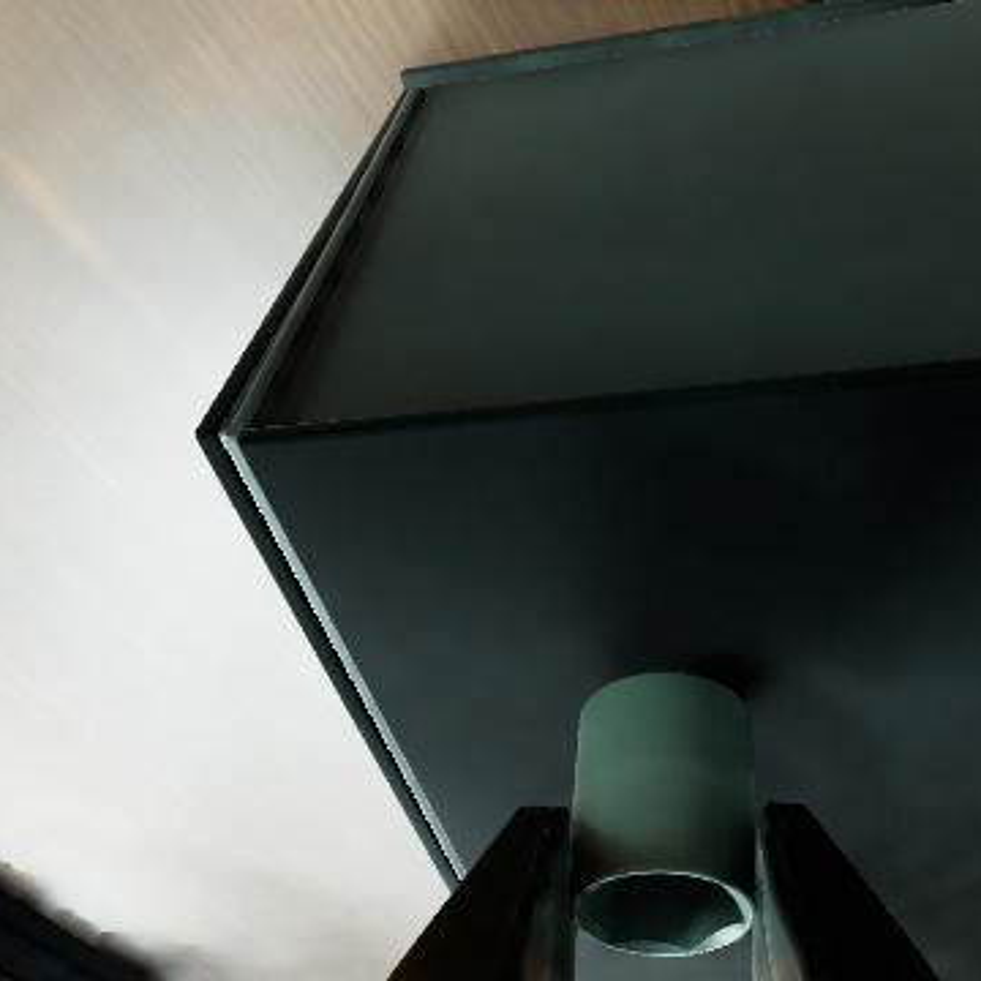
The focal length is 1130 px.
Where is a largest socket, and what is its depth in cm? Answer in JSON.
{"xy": [668, 777], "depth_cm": 9.2}
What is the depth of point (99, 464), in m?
0.215
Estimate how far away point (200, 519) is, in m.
0.222
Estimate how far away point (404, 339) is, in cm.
10.7
